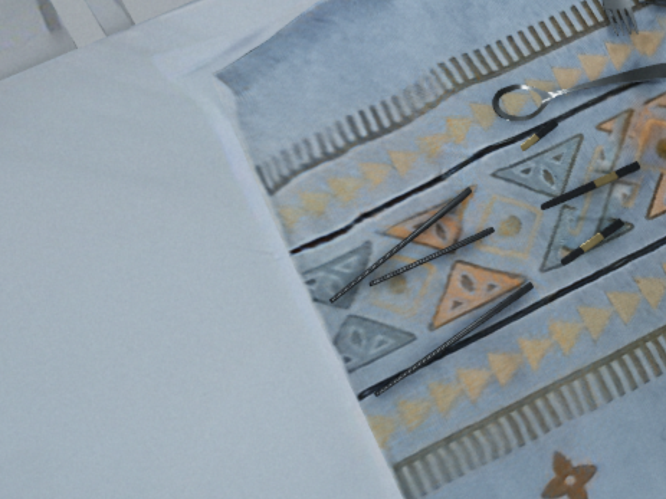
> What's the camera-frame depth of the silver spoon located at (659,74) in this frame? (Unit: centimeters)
Its depth is about 54.7 cm.
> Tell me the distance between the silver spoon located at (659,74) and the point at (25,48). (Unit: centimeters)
They're about 60.4 cm apart.
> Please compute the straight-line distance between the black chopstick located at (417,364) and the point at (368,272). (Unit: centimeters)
Roughly 8.3 cm.
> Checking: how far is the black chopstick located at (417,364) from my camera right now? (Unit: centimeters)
Its depth is about 49.4 cm.
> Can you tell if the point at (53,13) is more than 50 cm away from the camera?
yes
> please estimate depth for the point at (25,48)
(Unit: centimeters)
The depth is 67.8 cm.
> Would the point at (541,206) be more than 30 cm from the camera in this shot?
yes
